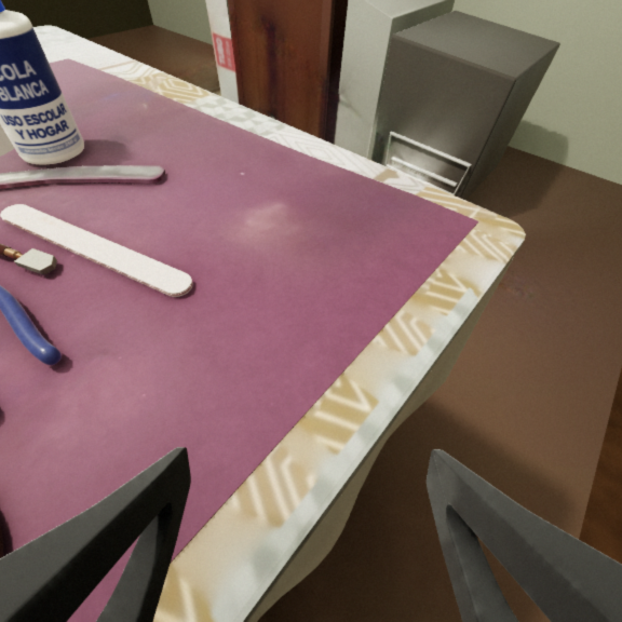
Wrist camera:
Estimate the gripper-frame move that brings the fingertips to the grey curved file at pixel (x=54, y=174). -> 22.4 cm to the left; 8.8 cm up; 24.5 cm forward.
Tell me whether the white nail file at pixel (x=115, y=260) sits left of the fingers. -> Yes.
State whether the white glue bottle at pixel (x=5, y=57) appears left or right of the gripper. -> Left.
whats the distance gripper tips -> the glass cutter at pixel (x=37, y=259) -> 24.1 cm.
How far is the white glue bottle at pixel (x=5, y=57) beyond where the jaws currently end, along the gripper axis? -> 22.8 cm.
